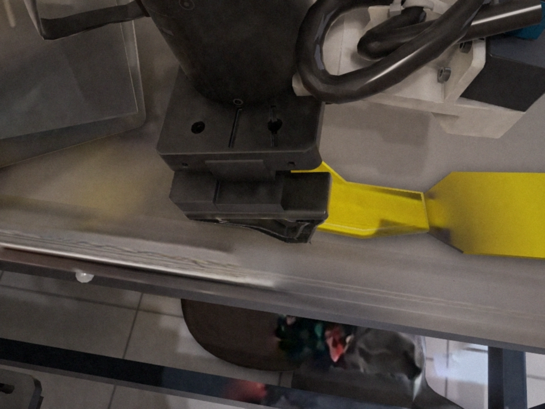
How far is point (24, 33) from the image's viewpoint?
329 millimetres

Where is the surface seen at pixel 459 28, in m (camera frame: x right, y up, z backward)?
(0.059, 0.055, -0.171)

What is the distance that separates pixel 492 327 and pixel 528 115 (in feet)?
0.49

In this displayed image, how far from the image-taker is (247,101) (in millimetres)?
207

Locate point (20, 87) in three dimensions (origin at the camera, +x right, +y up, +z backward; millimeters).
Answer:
(-143, 67, -311)

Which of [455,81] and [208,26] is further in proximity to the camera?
[455,81]

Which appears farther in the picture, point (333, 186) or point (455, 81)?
point (333, 186)

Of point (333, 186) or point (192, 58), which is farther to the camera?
point (333, 186)

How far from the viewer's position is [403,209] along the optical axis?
321 mm

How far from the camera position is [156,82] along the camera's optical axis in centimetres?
38.3

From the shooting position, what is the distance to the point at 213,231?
33.1cm

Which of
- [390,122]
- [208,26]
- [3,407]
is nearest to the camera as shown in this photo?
[208,26]

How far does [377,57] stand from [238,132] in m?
0.06

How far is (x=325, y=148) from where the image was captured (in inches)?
13.94

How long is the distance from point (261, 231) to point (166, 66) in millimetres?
176

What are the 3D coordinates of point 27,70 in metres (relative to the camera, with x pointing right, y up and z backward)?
(-0.142, 0.078, -0.316)

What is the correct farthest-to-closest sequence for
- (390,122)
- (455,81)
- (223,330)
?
(223,330), (390,122), (455,81)

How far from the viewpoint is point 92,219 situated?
0.33m

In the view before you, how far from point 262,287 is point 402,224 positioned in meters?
0.09

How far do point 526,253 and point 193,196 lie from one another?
0.20 meters

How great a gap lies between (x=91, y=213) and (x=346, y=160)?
163mm

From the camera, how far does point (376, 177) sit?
343 millimetres

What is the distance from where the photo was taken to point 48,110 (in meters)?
0.30
